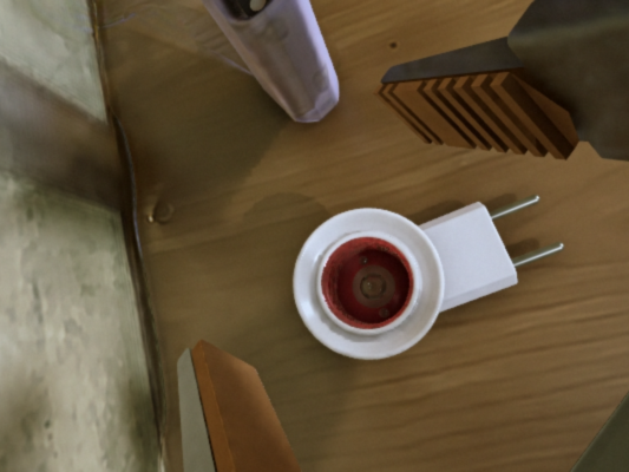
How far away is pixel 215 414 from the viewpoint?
0.236 ft

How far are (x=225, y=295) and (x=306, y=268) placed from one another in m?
0.06

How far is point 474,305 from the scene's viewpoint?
0.18 meters

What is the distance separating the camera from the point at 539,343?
0.559 ft

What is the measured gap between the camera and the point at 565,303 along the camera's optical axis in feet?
0.56

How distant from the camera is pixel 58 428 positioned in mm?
147

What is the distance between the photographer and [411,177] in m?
0.19

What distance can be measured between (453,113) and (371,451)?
14.0 cm

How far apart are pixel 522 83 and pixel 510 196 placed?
12.8 centimetres

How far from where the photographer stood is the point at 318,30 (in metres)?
0.16

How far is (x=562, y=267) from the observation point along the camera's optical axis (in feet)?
0.57

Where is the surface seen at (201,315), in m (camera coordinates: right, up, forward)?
(-0.048, -0.034, 0.200)

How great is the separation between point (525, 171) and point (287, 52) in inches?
3.88

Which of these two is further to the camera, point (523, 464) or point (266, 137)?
point (266, 137)

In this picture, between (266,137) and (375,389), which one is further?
(266,137)

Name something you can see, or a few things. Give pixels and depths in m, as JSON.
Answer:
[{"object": "white plug adapter socket", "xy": [372, 274], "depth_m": 0.167}, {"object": "lilac handheld fan", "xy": [295, 52], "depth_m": 0.152}]

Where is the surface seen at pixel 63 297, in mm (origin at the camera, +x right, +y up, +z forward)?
(-88, -22, 164)
